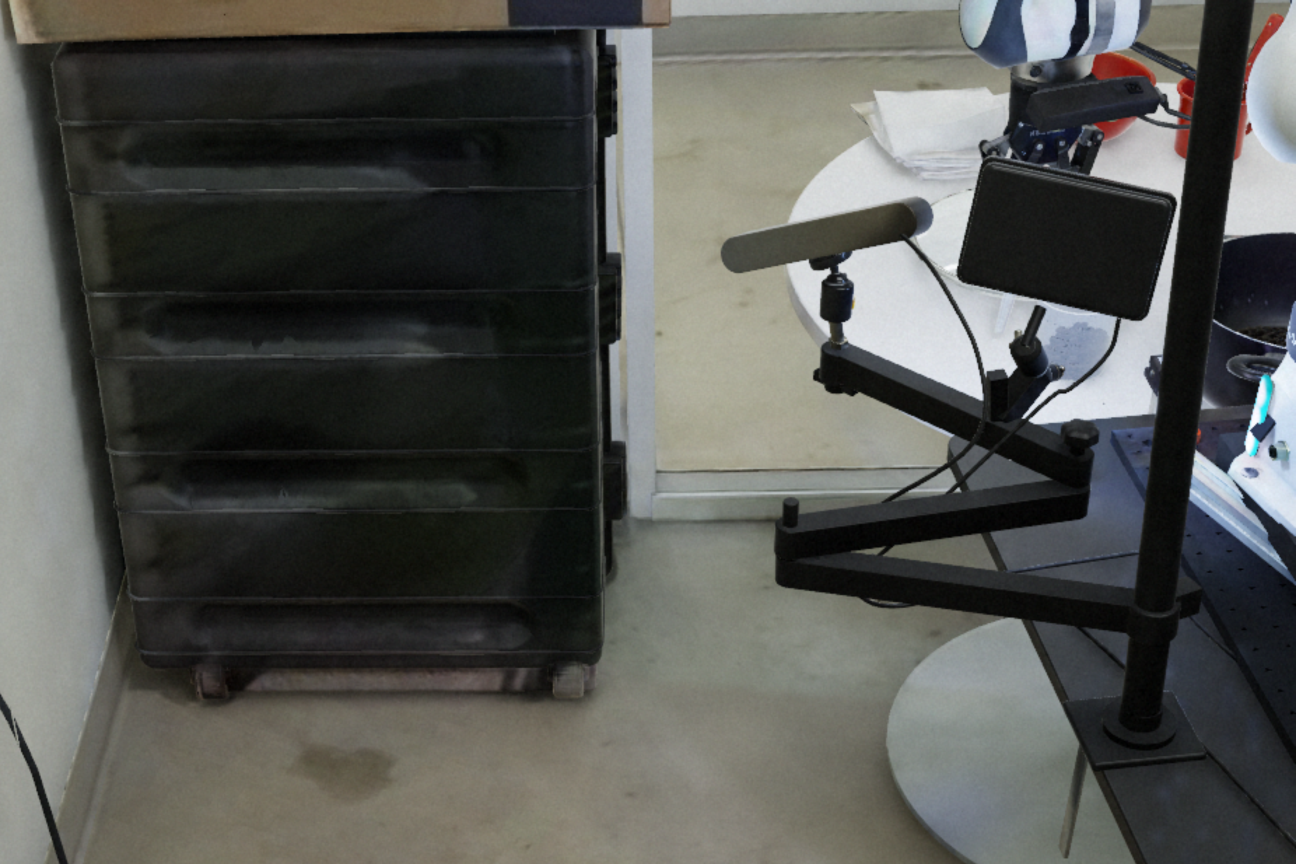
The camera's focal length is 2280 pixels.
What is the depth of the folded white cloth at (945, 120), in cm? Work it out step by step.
Actual span ≈ 14.4 cm
Edges: (883, 123), (1006, 118)
Apparent span = sqrt((1006 - 883)^2 + (123 - 118)^2) = 123 px
Depth = focal length * actual span / apparent span = 2280 * 14.4 / 123 = 266.9 cm
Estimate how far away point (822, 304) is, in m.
1.791
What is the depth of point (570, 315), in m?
2.736
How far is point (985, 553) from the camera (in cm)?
329.3
